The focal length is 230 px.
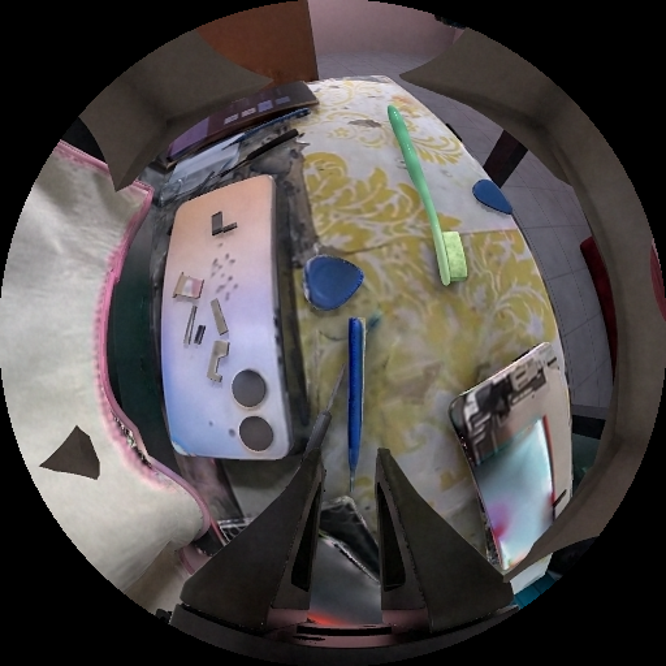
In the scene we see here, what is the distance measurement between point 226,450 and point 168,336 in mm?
70

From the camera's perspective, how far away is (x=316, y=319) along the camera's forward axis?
0.117 metres

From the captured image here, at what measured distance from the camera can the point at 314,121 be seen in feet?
0.467

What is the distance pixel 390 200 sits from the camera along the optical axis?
0.124 metres

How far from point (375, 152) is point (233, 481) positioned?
23.9 centimetres

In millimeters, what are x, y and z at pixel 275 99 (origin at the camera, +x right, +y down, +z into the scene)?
(-59, -238, 143)

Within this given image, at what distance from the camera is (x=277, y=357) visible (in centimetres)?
10.2

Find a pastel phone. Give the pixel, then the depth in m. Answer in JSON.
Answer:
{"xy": [203, 427], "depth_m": 0.099}

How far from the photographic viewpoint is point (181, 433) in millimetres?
99

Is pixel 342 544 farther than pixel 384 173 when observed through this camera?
No

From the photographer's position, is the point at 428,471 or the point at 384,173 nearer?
the point at 428,471

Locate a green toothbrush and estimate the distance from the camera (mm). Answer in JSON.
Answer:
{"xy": [449, 256], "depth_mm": 103}

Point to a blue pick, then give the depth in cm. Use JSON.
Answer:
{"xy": [336, 282], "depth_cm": 11.6}

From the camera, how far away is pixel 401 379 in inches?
4.31

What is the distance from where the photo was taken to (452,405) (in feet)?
0.299

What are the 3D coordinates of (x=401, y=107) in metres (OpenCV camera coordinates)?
(0.067, -0.221, 0.141)

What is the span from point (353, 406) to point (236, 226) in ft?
0.370

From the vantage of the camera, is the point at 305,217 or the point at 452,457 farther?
the point at 305,217

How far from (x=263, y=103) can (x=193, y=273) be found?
0.203 meters

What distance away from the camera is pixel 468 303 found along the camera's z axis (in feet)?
0.367
